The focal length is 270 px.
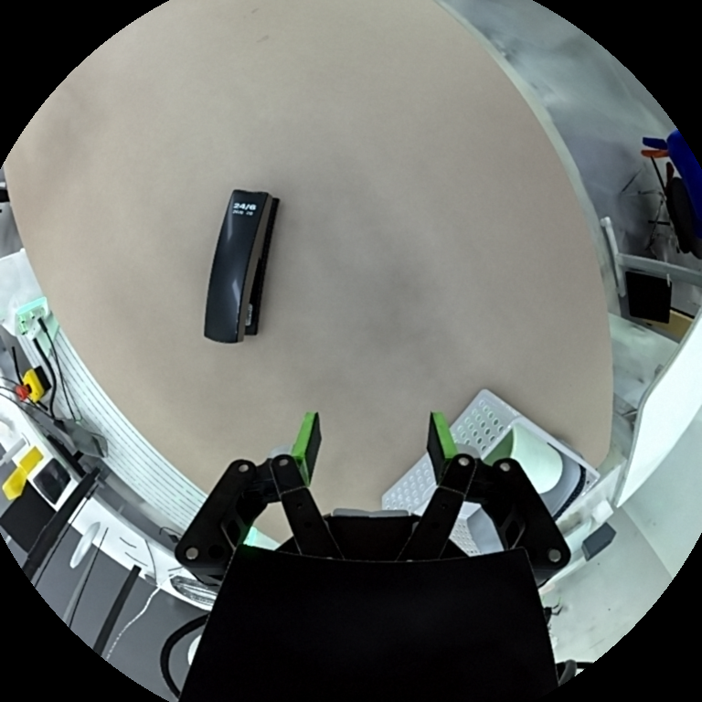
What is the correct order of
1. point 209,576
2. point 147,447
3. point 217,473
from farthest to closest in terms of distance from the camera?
point 147,447 > point 217,473 > point 209,576

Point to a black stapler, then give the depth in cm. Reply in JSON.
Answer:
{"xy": [242, 233], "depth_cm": 16.4}

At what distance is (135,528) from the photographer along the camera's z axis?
0.482m

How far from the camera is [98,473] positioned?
0.338 meters

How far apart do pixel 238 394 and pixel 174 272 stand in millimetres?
136

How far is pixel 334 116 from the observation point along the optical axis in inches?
6.59

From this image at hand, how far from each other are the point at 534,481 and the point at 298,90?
44.5 cm

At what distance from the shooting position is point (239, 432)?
275 millimetres

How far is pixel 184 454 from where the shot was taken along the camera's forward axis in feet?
0.944

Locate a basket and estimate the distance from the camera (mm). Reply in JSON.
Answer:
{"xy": [502, 411], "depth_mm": 220}

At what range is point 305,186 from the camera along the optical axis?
0.191 metres

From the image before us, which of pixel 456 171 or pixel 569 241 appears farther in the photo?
pixel 569 241

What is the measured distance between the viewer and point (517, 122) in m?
0.164

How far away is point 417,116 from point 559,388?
0.347 meters

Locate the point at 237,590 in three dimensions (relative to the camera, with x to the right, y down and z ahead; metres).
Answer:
(-0.018, 0.037, 0.028)

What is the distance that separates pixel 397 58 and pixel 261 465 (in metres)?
0.334

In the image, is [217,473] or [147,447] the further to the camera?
[147,447]

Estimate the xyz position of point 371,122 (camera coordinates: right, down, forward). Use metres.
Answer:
(0.017, -0.191, 0.171)

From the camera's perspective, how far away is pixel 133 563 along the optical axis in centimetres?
58.9
